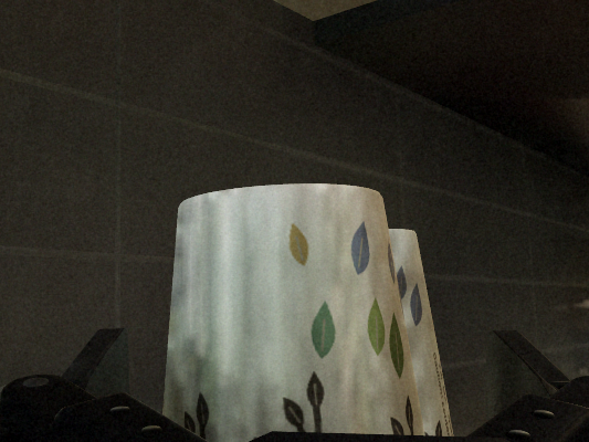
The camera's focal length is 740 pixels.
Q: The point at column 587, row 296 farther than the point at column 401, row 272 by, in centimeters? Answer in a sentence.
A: Depth-wise, the point at column 587, row 296 exceeds the point at column 401, row 272 by 108.0 centimetres.
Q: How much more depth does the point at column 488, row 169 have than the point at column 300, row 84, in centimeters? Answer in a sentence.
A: From the viewpoint, the point at column 488, row 169 is farther than the point at column 300, row 84 by approximately 35.1 centimetres.
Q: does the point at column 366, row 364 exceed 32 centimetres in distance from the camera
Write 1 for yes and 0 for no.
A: 0
